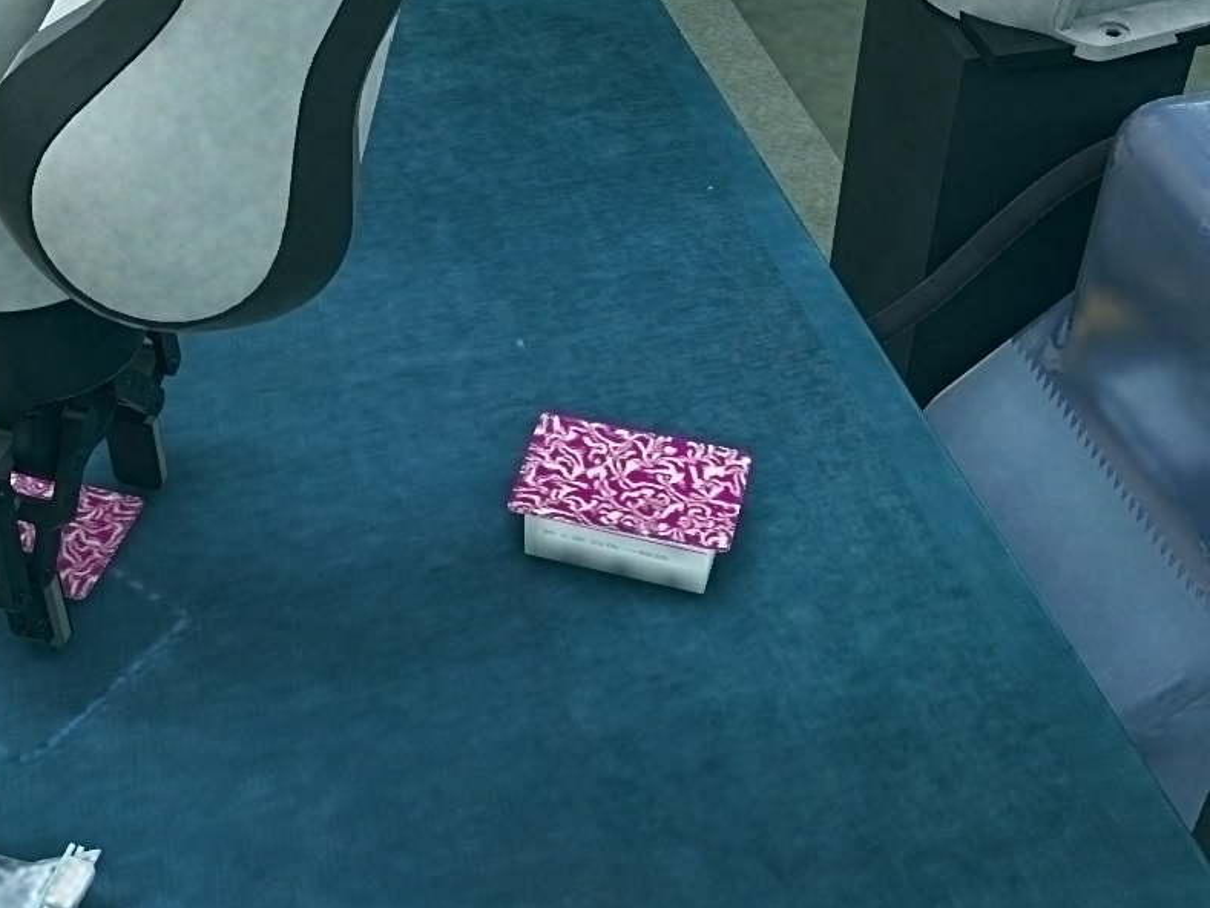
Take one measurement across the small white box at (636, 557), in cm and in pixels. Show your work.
Real span ≈ 7.4 cm
Opposite edges: (524, 536), (709, 572)
Apparent span = √((709 - 524)² + (572 - 536)²) = 188 px
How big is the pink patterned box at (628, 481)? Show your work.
Real span ≈ 8.7 cm
Opposite edges: (524, 460), (740, 504)
Apparent span = √((740 - 524)² + (504 - 460)²) = 220 px
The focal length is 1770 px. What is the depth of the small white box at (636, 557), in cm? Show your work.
Depth = focal length × real span / apparent span = 1770 × 7.4 / 188 = 69.7 cm
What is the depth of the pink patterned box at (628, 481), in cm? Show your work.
Depth = focal length × real span / apparent span = 1770 × 8.7 / 220 = 70.0 cm
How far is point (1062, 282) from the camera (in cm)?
110.8
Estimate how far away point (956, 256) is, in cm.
101.0
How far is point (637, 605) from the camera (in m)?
0.69
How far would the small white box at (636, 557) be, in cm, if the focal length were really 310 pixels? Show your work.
Depth = focal length × real span / apparent span = 310 × 7.4 / 188 = 12.2 cm
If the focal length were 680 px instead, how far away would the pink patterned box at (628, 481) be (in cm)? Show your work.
Depth = focal length × real span / apparent span = 680 × 8.7 / 220 = 26.9 cm
